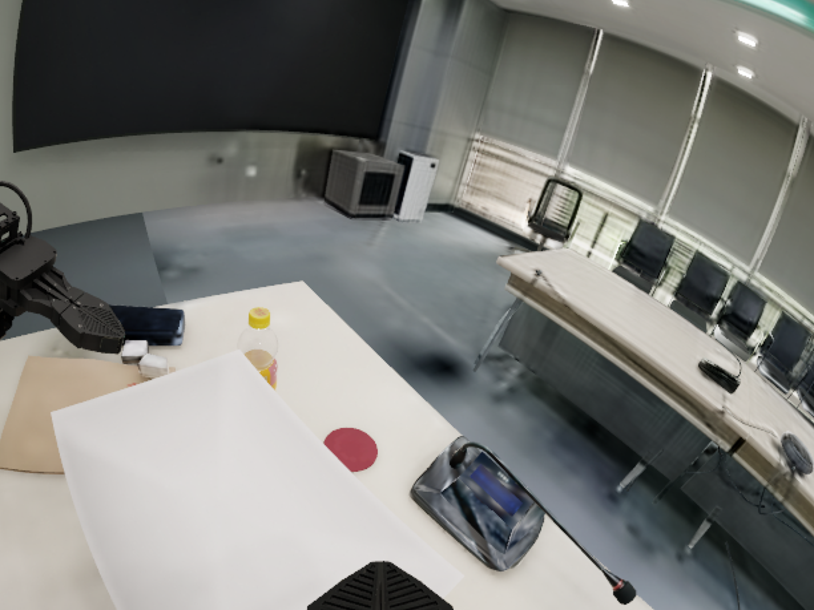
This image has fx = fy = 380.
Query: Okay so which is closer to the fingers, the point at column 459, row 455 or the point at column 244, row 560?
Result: point at column 244, row 560
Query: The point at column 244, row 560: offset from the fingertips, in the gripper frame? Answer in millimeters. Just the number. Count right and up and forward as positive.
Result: -97, -41, +82
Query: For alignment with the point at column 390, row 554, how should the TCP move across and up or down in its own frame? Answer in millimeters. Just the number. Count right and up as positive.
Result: +7, -46
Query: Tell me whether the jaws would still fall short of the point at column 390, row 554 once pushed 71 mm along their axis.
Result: yes
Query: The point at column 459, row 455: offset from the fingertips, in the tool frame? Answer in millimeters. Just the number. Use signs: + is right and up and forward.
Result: +118, -42, +411
